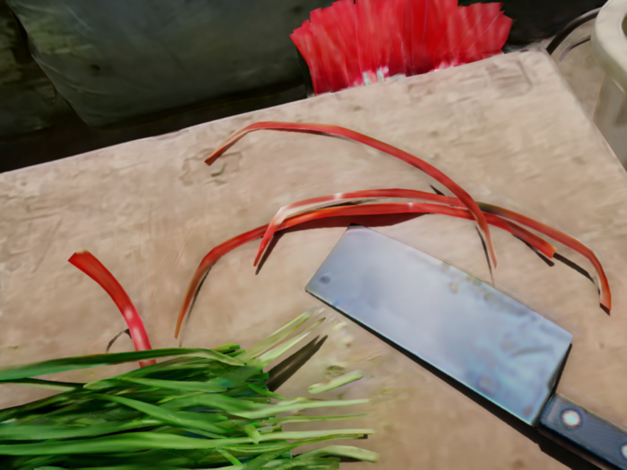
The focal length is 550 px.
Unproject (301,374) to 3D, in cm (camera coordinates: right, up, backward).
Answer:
(-0.8, -9.4, -37.0)

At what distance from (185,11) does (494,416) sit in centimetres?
77.0

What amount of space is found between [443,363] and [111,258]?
0.272 m

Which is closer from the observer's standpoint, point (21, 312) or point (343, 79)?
point (21, 312)

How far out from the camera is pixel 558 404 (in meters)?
0.318

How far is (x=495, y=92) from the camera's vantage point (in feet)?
1.545

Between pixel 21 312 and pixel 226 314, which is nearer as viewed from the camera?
pixel 226 314

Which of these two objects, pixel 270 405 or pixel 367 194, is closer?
pixel 270 405

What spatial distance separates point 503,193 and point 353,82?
0.179 meters

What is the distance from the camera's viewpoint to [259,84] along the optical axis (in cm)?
102.5

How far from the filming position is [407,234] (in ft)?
1.353

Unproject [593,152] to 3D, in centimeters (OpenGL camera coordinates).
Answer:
(21.6, 6.4, -42.4)

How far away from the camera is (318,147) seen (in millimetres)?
471

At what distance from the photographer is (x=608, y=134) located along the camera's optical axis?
0.610 m

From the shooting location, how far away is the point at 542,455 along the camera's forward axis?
321 mm

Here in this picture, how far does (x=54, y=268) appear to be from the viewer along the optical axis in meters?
0.450

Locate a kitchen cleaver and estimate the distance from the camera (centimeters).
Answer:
[452, 331], 36.2 centimeters

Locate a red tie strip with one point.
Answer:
(208, 160)

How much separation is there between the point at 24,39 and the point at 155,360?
2.859 feet
